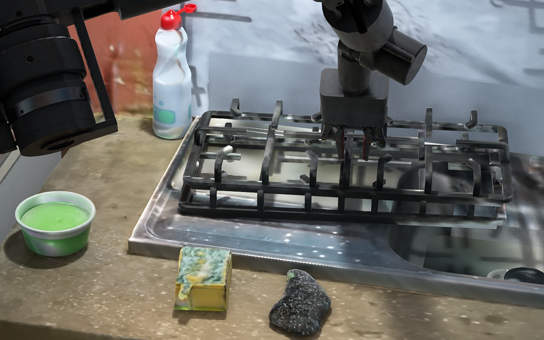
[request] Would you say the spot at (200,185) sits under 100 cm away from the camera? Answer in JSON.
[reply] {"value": false}
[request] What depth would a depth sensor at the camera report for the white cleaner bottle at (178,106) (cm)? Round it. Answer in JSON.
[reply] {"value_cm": 229}
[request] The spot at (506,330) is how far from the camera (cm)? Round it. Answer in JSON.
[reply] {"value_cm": 187}
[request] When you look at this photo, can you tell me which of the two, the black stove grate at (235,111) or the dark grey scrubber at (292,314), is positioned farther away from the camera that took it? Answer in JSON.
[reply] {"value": "black stove grate"}
